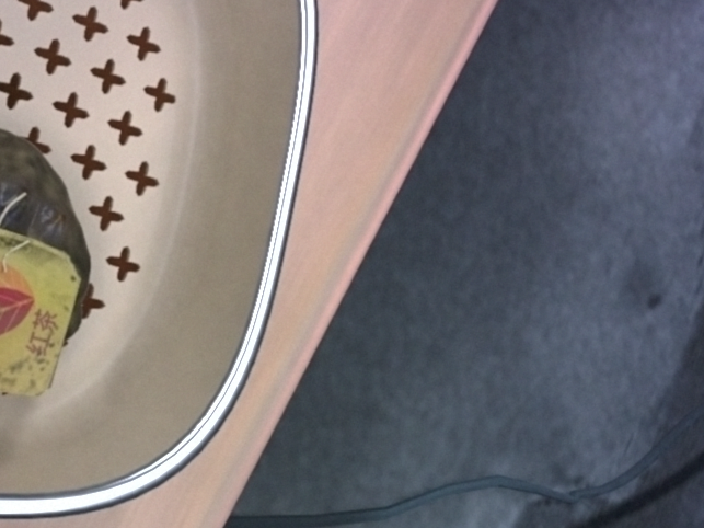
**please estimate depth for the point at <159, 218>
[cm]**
Close to 28.5 centimetres.

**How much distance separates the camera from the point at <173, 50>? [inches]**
Roughly 11.3 inches.

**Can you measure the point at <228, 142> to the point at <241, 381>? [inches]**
Around 2.1 inches, point to point.

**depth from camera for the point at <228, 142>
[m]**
Around 0.286 metres.

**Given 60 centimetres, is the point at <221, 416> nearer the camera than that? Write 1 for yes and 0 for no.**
1

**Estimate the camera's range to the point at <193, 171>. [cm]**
Somewhere near 28.9 centimetres.

